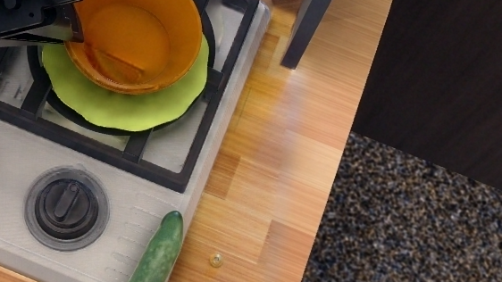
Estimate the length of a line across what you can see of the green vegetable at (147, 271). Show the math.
True span ≈ 1.8 cm
Endpoints: (136, 266), (166, 281)
Span in the image = sqrt((166 - 136)^2 + (281 - 266)^2) = 34 px
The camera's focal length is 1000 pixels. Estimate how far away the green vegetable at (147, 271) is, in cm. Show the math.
Distance = focal length * true span / span in the image = 1000 * 1.8 / 34 = 52.9 cm
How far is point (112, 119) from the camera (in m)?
0.57
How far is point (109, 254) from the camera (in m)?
0.57
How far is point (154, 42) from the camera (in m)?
0.58
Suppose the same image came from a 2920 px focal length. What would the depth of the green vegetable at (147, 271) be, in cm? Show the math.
Distance = focal length * true span / span in the image = 2920 * 1.8 / 34 = 154.6 cm
